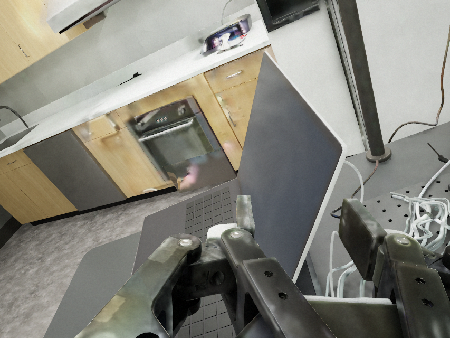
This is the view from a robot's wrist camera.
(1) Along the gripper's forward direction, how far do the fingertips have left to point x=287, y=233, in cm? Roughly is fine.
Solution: 13cm
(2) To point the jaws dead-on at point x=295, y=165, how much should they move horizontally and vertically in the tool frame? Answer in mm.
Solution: right by 31mm, down by 25mm
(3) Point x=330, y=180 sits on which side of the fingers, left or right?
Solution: right
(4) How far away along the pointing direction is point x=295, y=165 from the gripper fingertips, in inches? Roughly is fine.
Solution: 6in
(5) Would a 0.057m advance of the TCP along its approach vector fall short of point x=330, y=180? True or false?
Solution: true
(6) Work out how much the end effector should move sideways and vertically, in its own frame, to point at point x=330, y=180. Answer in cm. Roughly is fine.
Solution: right by 4cm, down by 1cm
